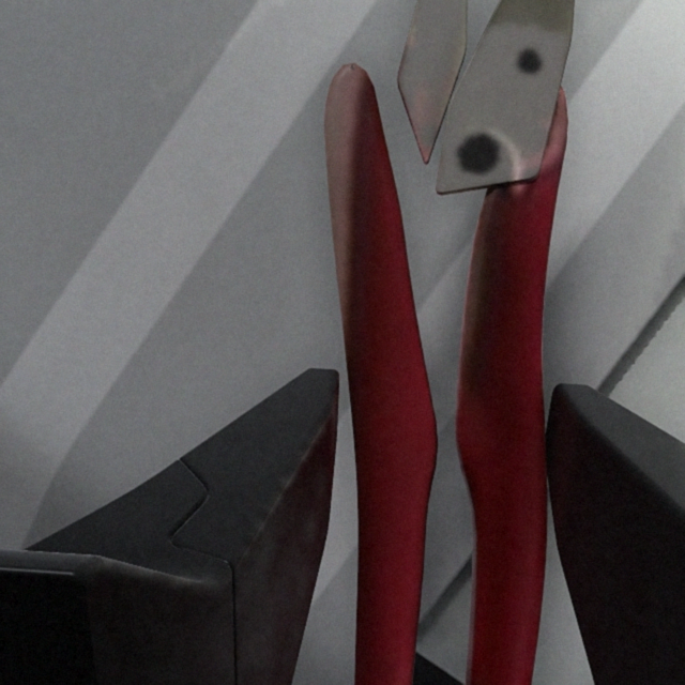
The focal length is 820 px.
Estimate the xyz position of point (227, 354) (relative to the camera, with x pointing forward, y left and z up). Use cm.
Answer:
(14.9, 2.1, -0.2)

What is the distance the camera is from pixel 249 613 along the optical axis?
0.212 ft

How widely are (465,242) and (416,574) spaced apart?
0.208 ft

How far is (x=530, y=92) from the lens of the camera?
108 mm

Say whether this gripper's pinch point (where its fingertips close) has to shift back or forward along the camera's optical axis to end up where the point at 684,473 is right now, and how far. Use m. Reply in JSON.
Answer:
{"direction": "back", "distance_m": 0.032}

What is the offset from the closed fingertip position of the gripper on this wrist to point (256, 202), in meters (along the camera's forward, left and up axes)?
(0.037, 0.026, 0.034)

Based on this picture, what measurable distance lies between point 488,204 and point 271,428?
4.5 centimetres

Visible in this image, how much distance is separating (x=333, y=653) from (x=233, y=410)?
0.162 ft

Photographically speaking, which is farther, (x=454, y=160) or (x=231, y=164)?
(x=231, y=164)

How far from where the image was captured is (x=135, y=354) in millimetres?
150

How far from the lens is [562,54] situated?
0.353ft

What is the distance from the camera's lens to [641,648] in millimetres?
76

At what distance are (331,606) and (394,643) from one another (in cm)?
5.1

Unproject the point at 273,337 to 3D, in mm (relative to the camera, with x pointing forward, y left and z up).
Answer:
(148, 12, 1)

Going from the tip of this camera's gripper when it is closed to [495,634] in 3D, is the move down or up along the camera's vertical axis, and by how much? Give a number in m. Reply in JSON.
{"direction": "down", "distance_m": 0.027}

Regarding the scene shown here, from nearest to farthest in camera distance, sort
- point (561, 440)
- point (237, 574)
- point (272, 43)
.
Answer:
1. point (237, 574)
2. point (561, 440)
3. point (272, 43)

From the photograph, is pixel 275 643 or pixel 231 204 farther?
pixel 231 204

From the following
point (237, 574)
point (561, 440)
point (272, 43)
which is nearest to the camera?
point (237, 574)

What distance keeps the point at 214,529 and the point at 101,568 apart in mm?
27

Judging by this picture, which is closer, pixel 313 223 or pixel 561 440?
pixel 561 440

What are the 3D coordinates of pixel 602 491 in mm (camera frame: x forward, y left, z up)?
(85, -27, -16)

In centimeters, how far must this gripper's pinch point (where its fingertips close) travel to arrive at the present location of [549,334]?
4.5

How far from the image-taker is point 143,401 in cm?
15.1

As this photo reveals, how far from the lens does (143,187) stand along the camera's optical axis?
0.15m

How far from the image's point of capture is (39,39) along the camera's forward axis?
146 millimetres

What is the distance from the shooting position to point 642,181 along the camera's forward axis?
142mm

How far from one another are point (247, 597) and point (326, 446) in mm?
30
